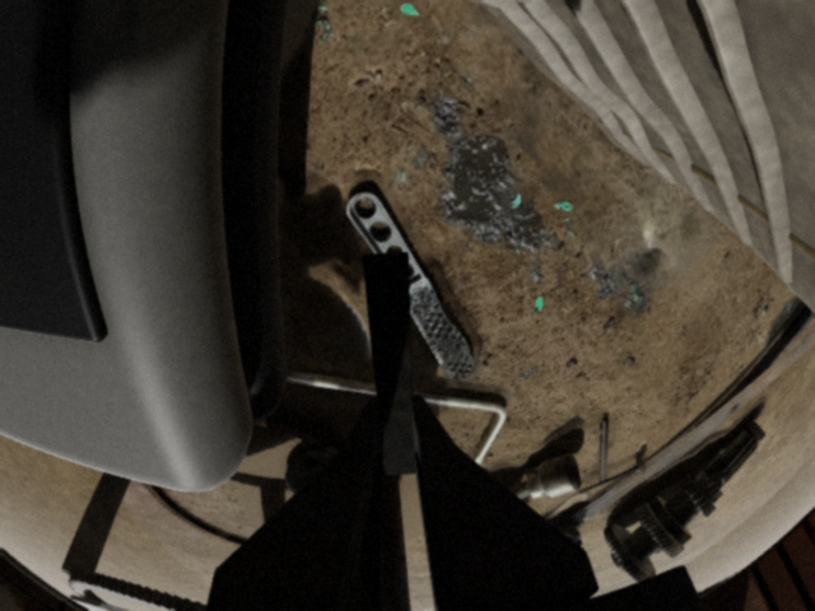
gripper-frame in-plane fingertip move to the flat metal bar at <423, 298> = Right: 0.03 metres; down: 0.08 metres.
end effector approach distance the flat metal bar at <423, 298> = 0.22 metres.
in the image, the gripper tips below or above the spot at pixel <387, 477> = Above.
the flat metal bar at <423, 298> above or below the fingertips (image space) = Above.
